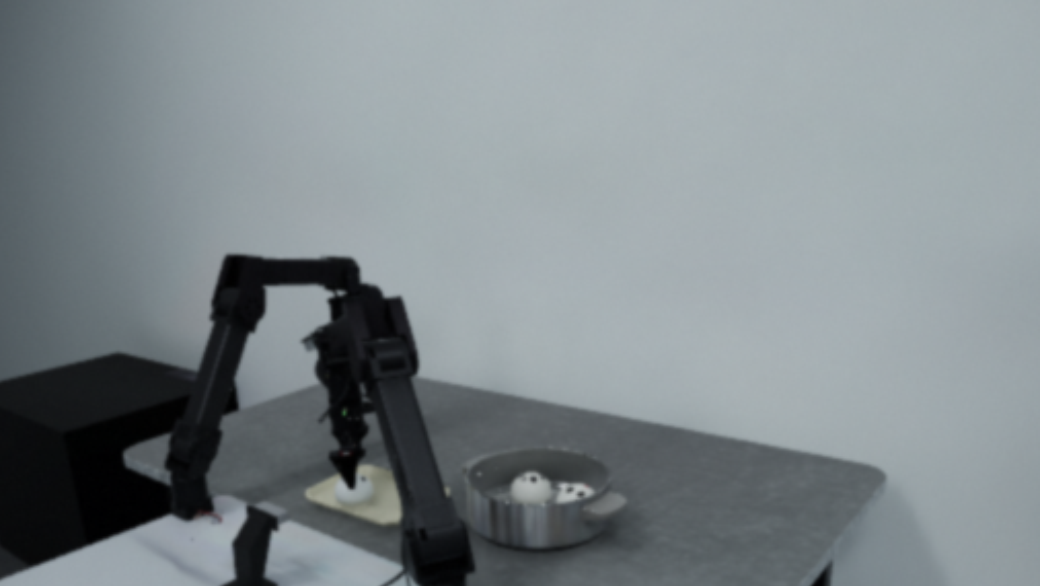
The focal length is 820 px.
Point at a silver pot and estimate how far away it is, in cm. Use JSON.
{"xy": [570, 467], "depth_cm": 144.6}
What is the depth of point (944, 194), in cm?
131.1
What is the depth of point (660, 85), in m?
1.567
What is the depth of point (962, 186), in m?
1.292
